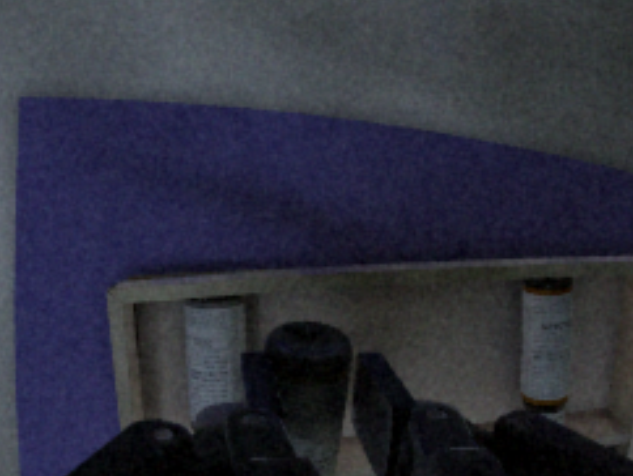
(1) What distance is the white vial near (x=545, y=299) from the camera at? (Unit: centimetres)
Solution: 26.9 cm
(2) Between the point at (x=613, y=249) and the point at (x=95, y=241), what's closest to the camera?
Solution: the point at (x=95, y=241)
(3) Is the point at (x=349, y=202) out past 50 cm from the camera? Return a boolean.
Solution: false
